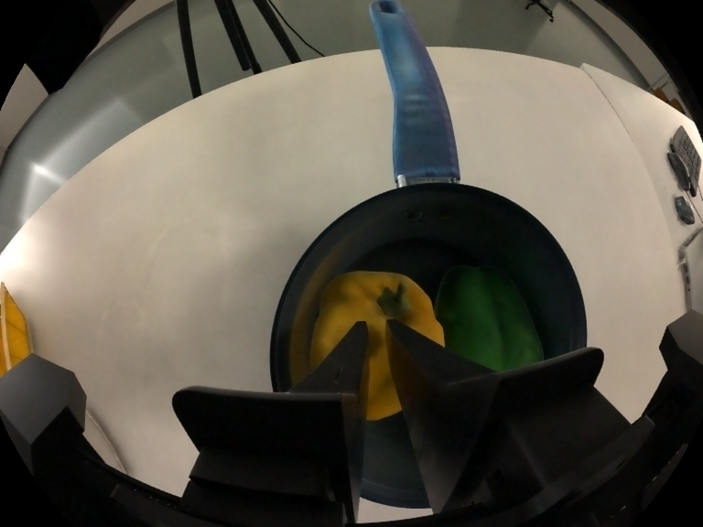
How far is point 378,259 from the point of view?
0.20m

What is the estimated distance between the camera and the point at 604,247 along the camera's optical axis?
0.670ft

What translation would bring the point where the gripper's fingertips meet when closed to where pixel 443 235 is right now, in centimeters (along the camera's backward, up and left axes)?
(-7.6, 4.8, -5.6)

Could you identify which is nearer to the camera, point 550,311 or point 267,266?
point 550,311

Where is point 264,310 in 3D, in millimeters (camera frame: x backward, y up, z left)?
(-194, -36, 67)

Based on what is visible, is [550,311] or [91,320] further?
[91,320]

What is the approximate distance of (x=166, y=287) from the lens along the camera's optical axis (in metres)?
0.20

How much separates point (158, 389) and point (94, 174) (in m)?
0.29

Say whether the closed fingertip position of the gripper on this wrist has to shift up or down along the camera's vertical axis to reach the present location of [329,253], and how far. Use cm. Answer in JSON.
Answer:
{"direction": "up", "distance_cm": 3.3}

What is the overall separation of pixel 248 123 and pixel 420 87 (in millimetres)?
183

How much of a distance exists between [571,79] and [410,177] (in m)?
0.45

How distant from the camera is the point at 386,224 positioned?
0.15m

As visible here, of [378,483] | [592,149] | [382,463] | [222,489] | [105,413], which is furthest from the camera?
[592,149]

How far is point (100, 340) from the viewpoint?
186mm

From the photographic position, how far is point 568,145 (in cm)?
22.7

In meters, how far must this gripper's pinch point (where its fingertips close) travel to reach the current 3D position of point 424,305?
0.04

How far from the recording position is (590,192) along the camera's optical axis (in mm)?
216

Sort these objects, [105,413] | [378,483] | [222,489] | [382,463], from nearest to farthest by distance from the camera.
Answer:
1. [222,489]
2. [378,483]
3. [382,463]
4. [105,413]

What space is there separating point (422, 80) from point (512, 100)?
0.721 ft

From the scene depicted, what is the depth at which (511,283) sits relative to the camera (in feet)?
0.50

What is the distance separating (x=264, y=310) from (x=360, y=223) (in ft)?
0.37

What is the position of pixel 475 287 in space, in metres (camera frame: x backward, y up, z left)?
(-0.149, -0.015, -0.076)

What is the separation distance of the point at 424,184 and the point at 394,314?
6.6 centimetres

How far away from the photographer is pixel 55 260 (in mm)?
202

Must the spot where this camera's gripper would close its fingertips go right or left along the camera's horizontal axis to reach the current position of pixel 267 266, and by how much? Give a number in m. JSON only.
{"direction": "left", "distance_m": 0.076}

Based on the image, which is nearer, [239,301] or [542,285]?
[542,285]

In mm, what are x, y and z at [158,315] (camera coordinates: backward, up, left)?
(-192, -47, 175)
